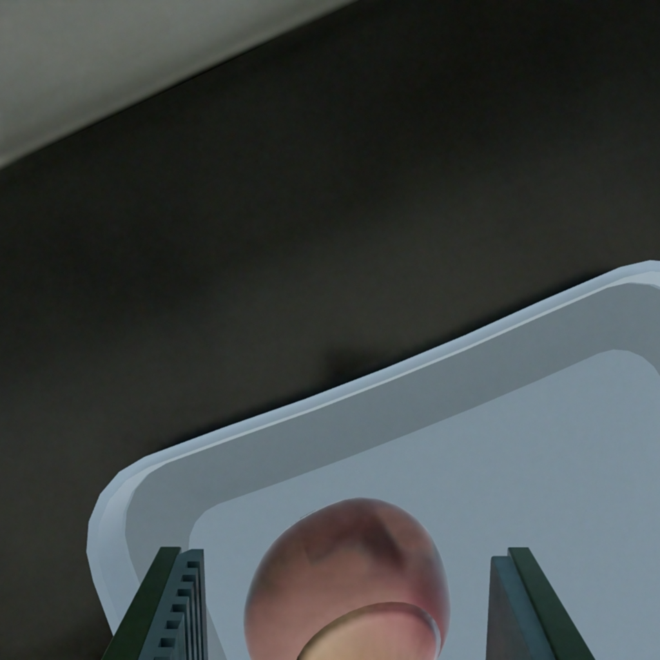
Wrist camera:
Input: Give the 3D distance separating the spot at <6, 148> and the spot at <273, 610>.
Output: About 9.9 centimetres.
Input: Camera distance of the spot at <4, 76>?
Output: Looks like 12.4 centimetres.
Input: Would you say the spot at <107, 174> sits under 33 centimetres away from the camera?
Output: Yes
